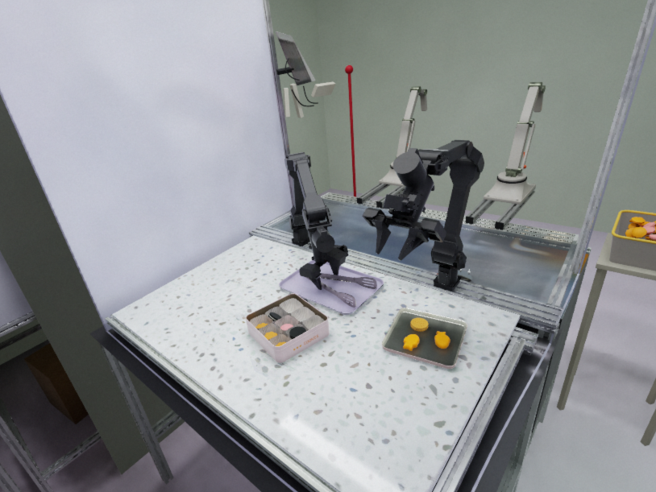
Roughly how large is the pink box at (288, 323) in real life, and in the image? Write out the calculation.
Actual size ≈ 19.4 cm
Endpoints: (258, 342), (316, 308)
Apparent size = √((316 - 258)² + (342 - 308)²) = 67 px
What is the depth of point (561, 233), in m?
1.403
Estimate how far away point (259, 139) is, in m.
1.694
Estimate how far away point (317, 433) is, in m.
0.805
